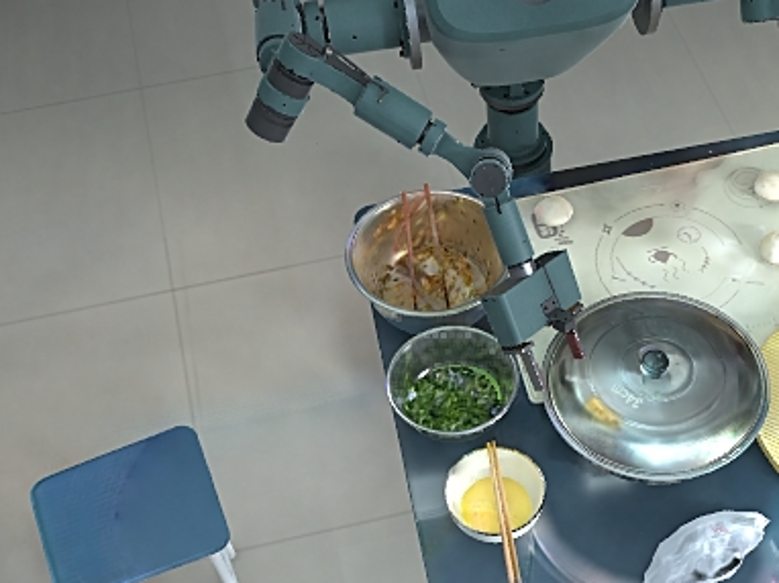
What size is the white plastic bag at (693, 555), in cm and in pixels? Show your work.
Physical size ~ 19.9 cm
Endpoints: (644, 578), (766, 523)
Size in pixels = sqrt((766 - 644)**2 + (578 - 523)**2) = 134 px
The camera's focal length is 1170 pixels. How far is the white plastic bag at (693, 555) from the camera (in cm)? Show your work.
Distance from the camera = focal length * physical size / size in pixels = 1170 * 19.9 / 134 = 173.8 cm
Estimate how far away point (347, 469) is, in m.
2.739
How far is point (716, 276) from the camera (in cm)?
201.4
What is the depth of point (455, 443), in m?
1.852
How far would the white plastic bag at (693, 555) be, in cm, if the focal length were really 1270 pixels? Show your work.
Distance from the camera = focal length * physical size / size in pixels = 1270 * 19.9 / 134 = 188.6 cm
